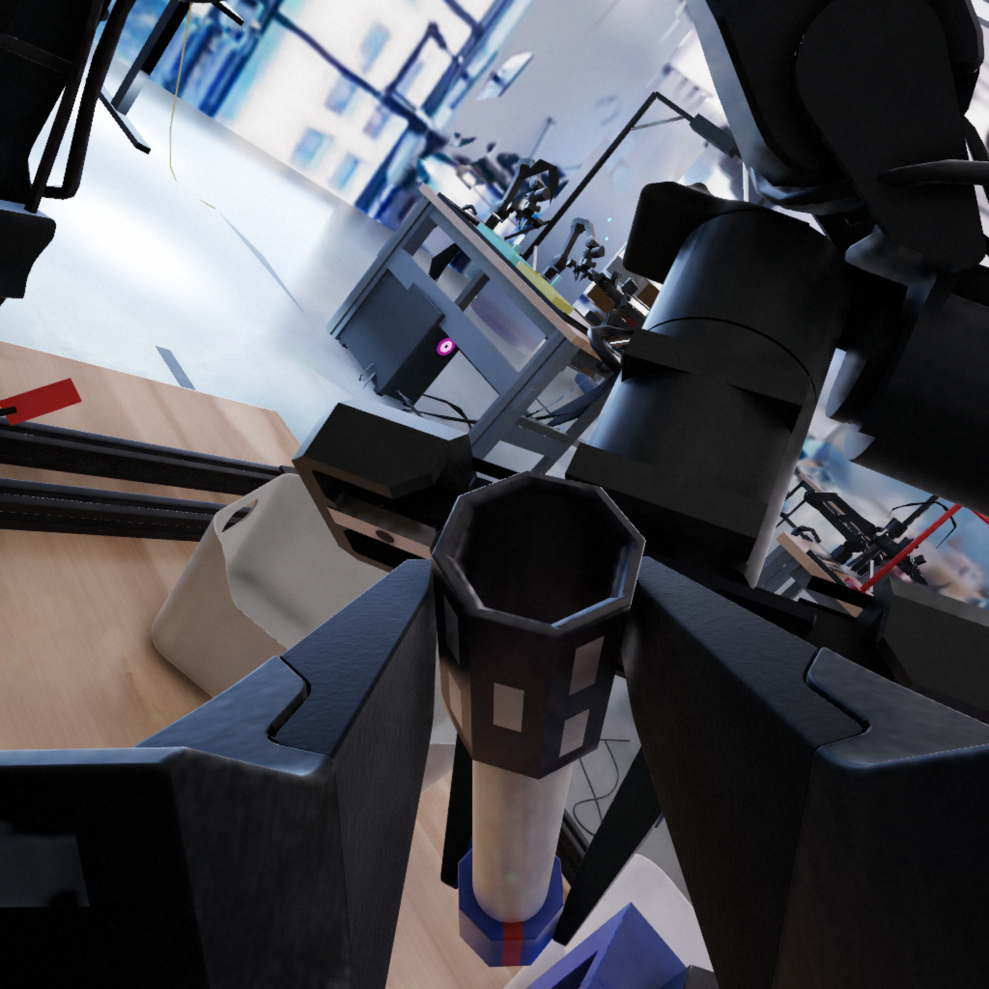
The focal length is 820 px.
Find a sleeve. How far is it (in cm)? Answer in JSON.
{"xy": [521, 671], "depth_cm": 8.8}
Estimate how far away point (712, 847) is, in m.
0.076
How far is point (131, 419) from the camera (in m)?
0.607
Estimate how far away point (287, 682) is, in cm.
6.7
